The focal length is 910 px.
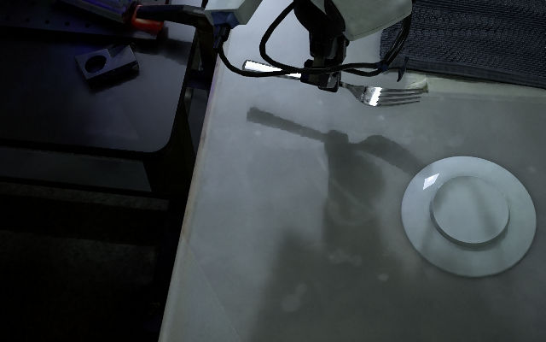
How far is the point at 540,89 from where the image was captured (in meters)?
1.024

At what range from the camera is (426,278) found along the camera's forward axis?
0.918 metres

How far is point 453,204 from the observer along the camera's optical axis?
94.1cm

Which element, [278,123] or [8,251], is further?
[8,251]

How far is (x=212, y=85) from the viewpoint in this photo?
1043mm

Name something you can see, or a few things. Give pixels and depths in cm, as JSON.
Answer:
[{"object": "fork", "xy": [368, 96], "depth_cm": 98.3}, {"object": "bracket", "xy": [115, 61], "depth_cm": 107.6}, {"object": "white plate", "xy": [451, 227], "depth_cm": 92.8}]

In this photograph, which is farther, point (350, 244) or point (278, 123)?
point (278, 123)

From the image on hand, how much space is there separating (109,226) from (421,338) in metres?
1.023

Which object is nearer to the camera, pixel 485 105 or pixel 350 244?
pixel 350 244

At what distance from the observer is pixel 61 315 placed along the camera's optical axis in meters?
1.708

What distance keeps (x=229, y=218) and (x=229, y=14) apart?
23.9cm

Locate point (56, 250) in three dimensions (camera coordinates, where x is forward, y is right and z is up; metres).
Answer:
(1.773, -0.421, -0.155)

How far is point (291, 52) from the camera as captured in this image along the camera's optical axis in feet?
3.477

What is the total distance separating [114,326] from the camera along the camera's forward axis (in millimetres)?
1695

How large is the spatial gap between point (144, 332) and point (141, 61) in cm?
74.3

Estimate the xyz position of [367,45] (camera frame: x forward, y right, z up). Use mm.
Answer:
(1061, 110, 146)

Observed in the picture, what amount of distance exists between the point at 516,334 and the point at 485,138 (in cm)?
22.2

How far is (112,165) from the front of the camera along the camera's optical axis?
5.731 ft
